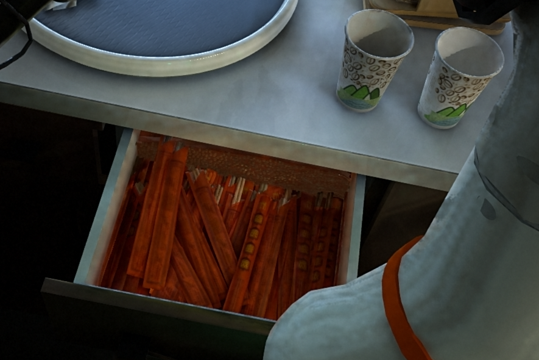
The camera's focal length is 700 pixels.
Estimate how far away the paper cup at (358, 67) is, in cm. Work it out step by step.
True span ≈ 13.3 cm
Endpoints: (338, 100), (392, 13)
Span in pixels = √((392 − 338)² + (100 − 13)²) = 102 px
Depth = focal length × true span / span in pixels = 700 × 13.3 / 102 = 91.3 cm
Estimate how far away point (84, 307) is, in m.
0.83
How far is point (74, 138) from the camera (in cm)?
99.1
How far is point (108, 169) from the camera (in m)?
1.08
